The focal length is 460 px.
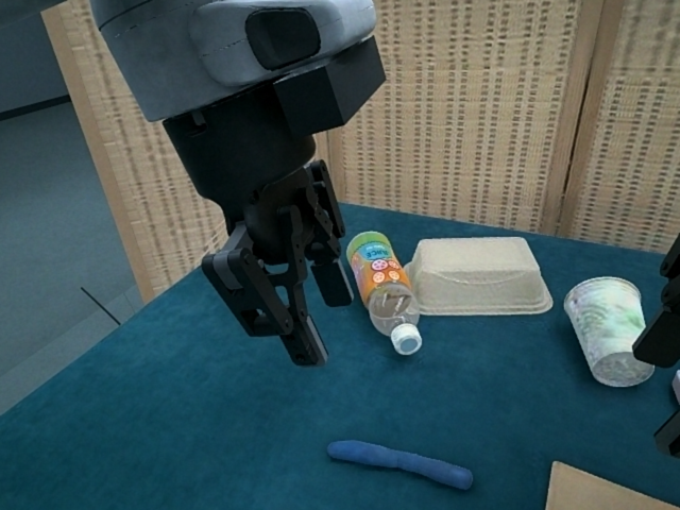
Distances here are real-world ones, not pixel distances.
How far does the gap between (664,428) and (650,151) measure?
77.6 cm

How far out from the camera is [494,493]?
0.374 meters

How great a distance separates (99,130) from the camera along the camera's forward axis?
919 millimetres

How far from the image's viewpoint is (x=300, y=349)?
28.4cm

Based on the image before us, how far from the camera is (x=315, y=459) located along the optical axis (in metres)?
0.412

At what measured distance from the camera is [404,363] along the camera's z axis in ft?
1.650

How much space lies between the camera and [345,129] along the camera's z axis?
102.5 centimetres

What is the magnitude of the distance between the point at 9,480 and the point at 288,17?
0.467m

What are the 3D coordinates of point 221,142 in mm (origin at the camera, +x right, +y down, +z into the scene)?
(-59, -56, 230)

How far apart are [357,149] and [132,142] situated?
18.66 inches

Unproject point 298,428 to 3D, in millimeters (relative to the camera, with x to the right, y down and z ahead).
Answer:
(-40, 166, 441)

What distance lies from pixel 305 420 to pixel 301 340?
202 mm

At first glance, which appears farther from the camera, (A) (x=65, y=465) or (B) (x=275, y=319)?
(A) (x=65, y=465)

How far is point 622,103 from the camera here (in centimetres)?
81.3

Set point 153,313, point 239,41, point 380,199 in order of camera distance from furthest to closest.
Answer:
point 380,199 → point 153,313 → point 239,41

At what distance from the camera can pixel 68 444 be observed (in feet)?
1.461

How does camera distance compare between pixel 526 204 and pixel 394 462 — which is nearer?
pixel 394 462
